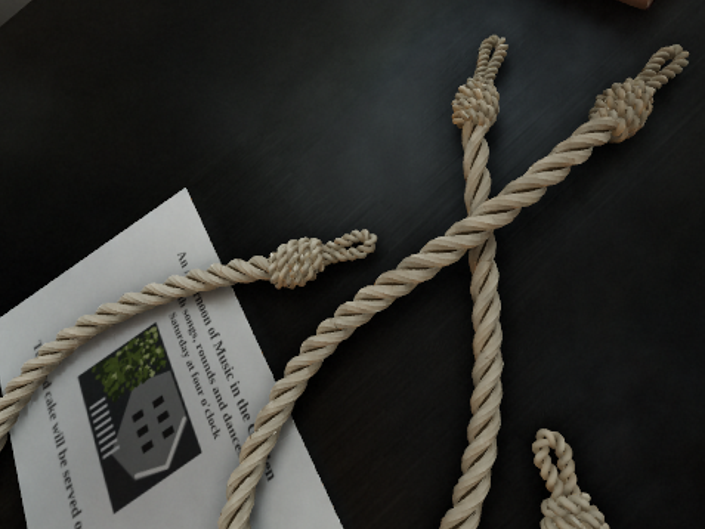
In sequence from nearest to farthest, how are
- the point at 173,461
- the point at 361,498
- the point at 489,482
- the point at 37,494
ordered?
the point at 489,482
the point at 361,498
the point at 173,461
the point at 37,494

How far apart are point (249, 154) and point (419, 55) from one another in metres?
0.103

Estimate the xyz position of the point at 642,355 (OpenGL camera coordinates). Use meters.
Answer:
(0.108, -0.033, -0.124)

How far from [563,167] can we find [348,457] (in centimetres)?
14.3

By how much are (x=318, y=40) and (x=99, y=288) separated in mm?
175

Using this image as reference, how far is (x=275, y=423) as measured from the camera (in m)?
0.160

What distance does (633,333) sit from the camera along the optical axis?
126mm

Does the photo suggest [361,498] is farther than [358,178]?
No

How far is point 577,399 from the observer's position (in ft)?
0.426

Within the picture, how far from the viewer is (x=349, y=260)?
175mm

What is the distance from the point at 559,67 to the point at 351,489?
0.670 feet

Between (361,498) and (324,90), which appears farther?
(324,90)

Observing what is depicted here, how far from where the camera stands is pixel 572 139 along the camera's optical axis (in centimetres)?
13.0

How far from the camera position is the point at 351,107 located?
19.3cm

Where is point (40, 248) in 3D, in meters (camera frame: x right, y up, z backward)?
(-0.168, 0.011, -0.245)

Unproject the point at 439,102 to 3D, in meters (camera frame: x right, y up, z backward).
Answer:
(0.045, 0.080, -0.175)

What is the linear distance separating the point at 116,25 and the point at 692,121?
0.341m

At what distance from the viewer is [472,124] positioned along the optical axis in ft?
0.501

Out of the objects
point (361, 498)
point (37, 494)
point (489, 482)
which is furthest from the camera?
point (37, 494)

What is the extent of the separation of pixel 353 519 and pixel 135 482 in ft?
0.323

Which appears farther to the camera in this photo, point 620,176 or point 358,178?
point 358,178

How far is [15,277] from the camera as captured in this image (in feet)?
0.808

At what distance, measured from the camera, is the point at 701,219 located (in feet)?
0.407
